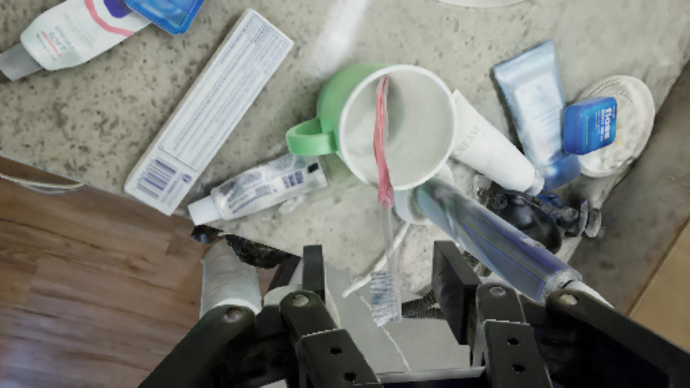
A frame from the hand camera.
Q: The white tube at (471, 147) or the white toothpaste box at (179, 170): which one is nearer the camera?
A: white toothpaste box
Q: The point at (648, 18) or the toothbrush at (383, 290): which one is nearer the camera?
A: toothbrush at (383, 290)
Q: The point at (289, 189) or the point at (411, 276): which one is nearer the camera?
A: point at (289, 189)
Q: The point at (683, 158) or the point at (140, 278): which one is nearer the camera?
A: point at (683, 158)
Q: The point at (162, 66) or the point at (497, 346): which one is nearer the camera?
A: point at (497, 346)
